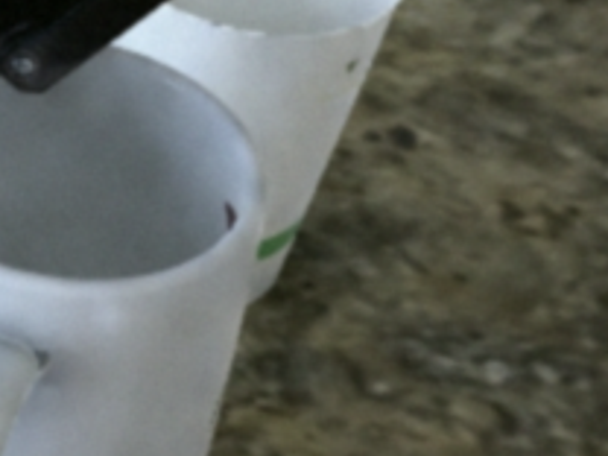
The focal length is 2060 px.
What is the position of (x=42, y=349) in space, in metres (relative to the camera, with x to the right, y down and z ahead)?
(-0.053, 0.024, 0.414)

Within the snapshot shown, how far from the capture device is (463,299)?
0.645 m

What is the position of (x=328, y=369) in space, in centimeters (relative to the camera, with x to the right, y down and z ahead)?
(0.7, 4.2, 60.8)

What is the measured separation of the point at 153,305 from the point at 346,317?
217 mm

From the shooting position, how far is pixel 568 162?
0.712 m

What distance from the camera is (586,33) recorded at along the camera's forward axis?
77.8 cm

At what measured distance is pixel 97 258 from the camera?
0.508 metres

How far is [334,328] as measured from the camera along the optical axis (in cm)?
62.2

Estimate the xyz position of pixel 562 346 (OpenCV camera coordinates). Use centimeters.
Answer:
(7.9, 3.6, 63.8)

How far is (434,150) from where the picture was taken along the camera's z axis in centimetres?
70.1

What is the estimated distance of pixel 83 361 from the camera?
0.418 meters

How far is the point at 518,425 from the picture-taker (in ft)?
1.990

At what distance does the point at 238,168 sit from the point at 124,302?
0.056 m

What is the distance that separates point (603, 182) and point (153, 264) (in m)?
0.251

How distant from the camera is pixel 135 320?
0.415 meters
